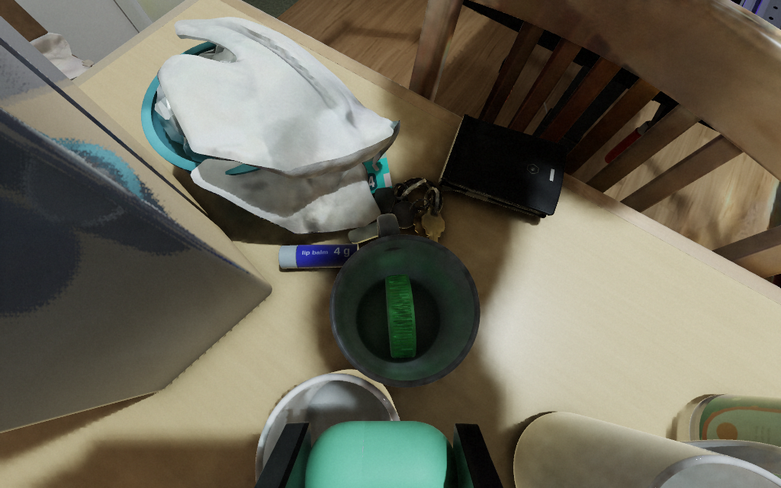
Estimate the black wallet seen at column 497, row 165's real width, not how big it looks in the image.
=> ~11.0 cm
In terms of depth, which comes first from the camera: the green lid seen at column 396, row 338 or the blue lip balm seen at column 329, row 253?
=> The green lid
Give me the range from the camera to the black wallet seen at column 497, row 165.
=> ~28.3 cm
